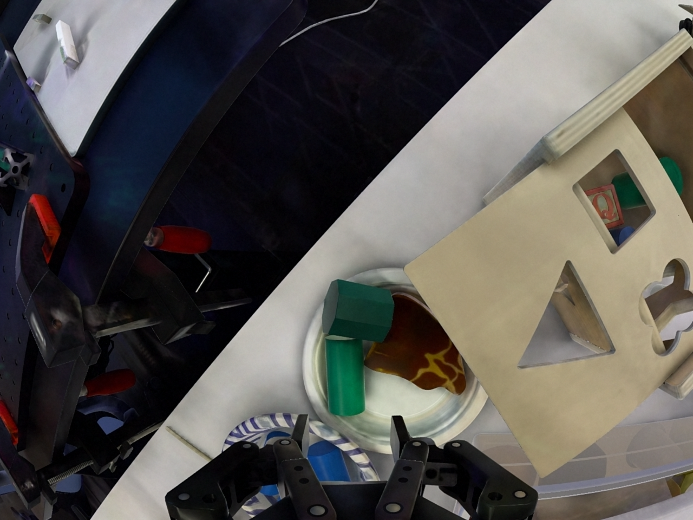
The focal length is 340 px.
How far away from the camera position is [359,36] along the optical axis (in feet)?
3.378

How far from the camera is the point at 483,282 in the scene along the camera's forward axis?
0.127 meters

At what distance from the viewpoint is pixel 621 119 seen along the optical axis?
111 mm

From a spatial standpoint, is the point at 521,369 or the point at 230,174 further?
the point at 230,174

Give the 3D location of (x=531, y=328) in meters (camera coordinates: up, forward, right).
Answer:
(-0.028, 0.123, 0.075)

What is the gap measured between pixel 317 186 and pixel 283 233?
0.188 m

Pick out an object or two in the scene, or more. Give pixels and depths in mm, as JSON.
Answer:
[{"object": "dark green block", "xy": [366, 318], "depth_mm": 221}, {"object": "green cylinder", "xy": [349, 402], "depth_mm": 239}, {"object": "white rectangular panel", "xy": [69, 76], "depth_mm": 157}]

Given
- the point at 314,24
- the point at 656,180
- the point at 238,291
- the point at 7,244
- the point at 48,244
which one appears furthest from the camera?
the point at 314,24

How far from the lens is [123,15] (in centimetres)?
14.5

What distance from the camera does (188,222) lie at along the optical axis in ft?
3.828

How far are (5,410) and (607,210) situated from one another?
517 mm

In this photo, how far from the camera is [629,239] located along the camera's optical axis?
11.3cm

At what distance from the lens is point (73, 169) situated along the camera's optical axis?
0.145 meters

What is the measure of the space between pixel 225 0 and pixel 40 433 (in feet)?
1.139

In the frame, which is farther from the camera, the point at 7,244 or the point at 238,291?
the point at 238,291

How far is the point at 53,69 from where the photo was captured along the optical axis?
164 mm

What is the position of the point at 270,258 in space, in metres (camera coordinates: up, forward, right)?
(0.004, 0.639, -0.144)

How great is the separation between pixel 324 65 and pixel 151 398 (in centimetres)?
139.7
